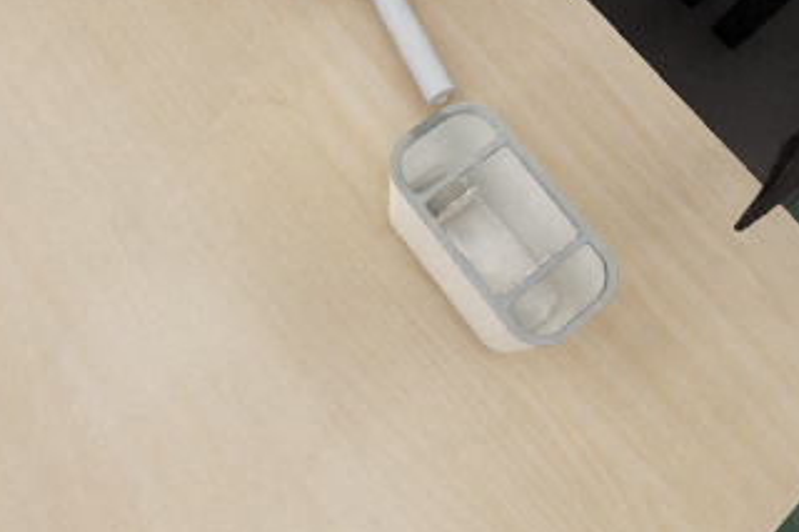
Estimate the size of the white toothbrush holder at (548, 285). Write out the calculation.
Real span ≈ 15.0 cm
Edges: (409, 131), (576, 332)
Span in pixels = √((576 − 409)² + (332 − 131)²) = 261 px
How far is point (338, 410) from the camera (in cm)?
43.1
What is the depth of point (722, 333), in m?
0.480
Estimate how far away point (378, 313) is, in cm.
45.4
